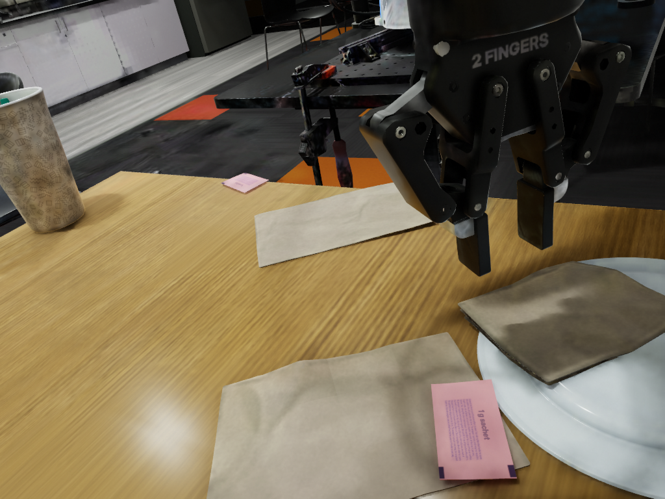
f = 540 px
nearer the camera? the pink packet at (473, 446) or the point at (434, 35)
the point at (434, 35)
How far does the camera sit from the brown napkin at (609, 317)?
315 millimetres
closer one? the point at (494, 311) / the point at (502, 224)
the point at (494, 311)
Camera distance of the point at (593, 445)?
256 millimetres
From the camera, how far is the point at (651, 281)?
336 millimetres
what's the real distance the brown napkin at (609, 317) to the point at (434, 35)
200 millimetres
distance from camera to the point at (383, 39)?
831 millimetres
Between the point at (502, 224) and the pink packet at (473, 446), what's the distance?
229 millimetres
